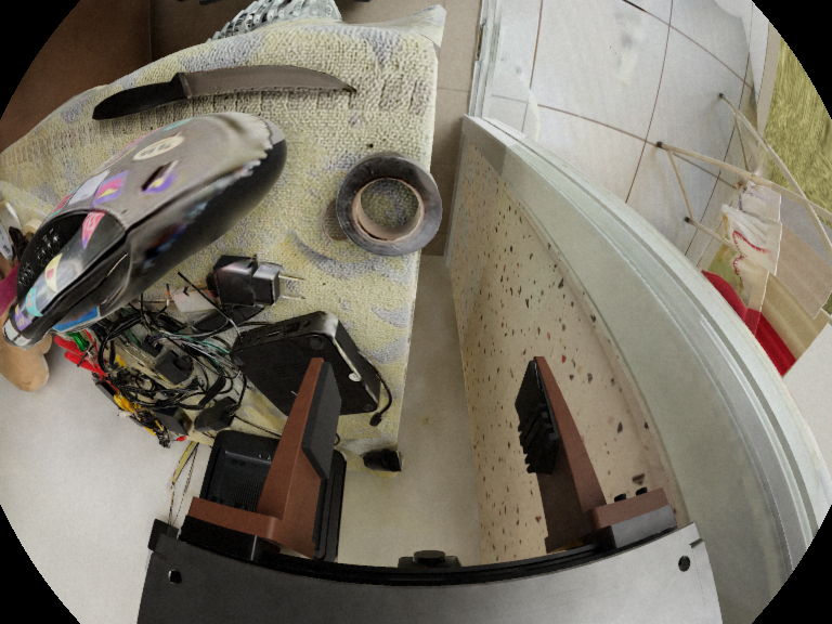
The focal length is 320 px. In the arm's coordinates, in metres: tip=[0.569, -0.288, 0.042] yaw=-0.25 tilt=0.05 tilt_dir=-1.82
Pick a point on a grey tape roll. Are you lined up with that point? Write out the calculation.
Grey tape roll: at (416, 178)
Going straight down, the gripper lands at: (423, 238)
Error right in the picture ≈ -0.005 m
Error up in the picture ≈ 0.042 m
Picture right, in the arm's axes = (cos(yaw), sin(yaw)) = (cos(-0.25), sin(-0.25)) = (0.969, -0.247)
Picture up, in the arm's axes = (-sin(yaw), cos(yaw)) = (0.247, 0.969)
Move = error right × picture right + error up × picture up = -0.005 × (0.969, -0.247) + 0.042 × (0.247, 0.969) = (0.006, 0.042) m
Goal = tip + move = (0.569, -0.288) + (0.006, 0.042) = (0.575, -0.246) m
Distance to move = √(0.006² + 0.042²) = 0.042 m
Lined up (within 0.02 m)? 0.042 ≥ 0.02, so no
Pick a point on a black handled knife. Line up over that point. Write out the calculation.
Black handled knife: at (181, 90)
Going straight down, the gripper lands at: (423, 238)
Error right in the picture ≈ -0.163 m
Error up in the picture ≈ 0.124 m
Picture right, in the arm's axes = (cos(yaw), sin(yaw)) = (cos(-0.25), sin(-0.25)) = (0.969, -0.247)
Picture up, in the arm's axes = (-sin(yaw), cos(yaw)) = (0.247, 0.969)
Move = error right × picture right + error up × picture up = -0.163 × (0.969, -0.247) + 0.124 × (0.247, 0.969) = (-0.127, 0.160) m
Goal = tip + move = (0.569, -0.288) + (-0.127, 0.160) = (0.442, -0.128) m
Distance to move = √((-0.127)² + 0.160²) = 0.204 m
Lined up to begin with (within 0.02 m)? 0.204 ≥ 0.02, so no
